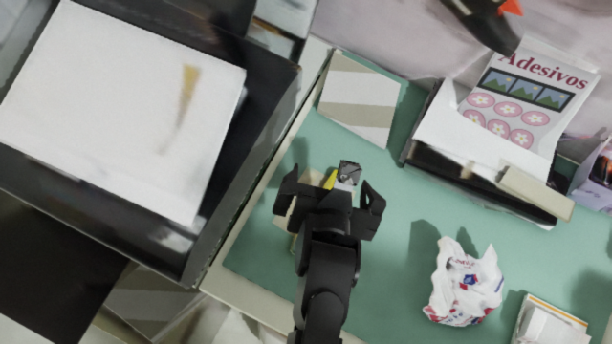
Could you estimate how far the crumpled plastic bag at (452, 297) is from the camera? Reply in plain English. From where the picture was taken, the crumpled plastic bag at (452, 297) is about 110 cm away.
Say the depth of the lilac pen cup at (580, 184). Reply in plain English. The lilac pen cup at (580, 184) appears at a camera distance of 115 cm.
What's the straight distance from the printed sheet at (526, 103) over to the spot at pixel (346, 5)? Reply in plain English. The distance separating the printed sheet at (526, 103) and the spot at pixel (346, 5) is roughly 33 cm.
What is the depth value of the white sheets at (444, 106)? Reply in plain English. The z-distance from the camera to the white sheets at (444, 106) is 120 cm.
